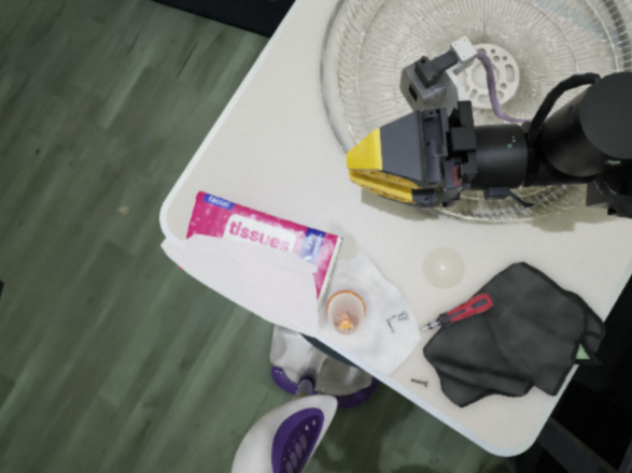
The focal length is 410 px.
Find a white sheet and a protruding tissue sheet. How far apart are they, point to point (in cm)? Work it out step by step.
White sheet: pixel (391, 349), depth ≈ 57.5 cm
Protruding tissue sheet: pixel (267, 277), depth ≈ 49.5 cm
Offset in the image plane ≈ 20.0 cm
Depth offset = 57.5 − 49.5 = 8.0 cm
Total distance = √(offset in the image plane² + depth offset²) = √(20.0² + 8.0²) = 21.5 cm
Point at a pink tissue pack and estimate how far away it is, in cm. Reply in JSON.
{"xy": [210, 219], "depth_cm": 52.6}
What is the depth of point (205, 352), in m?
1.124
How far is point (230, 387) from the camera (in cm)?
111.2
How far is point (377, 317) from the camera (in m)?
0.578
